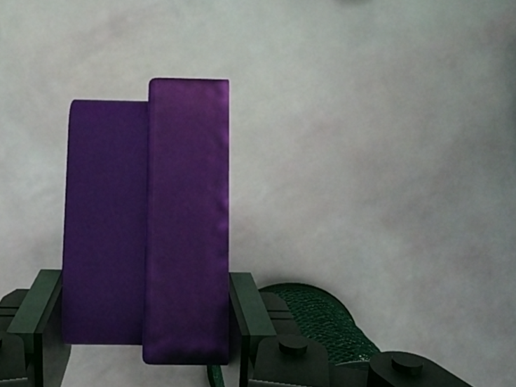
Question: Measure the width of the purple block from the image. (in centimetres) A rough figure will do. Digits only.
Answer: 4

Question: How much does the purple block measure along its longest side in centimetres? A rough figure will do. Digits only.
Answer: 6

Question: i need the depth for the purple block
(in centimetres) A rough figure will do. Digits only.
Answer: 14

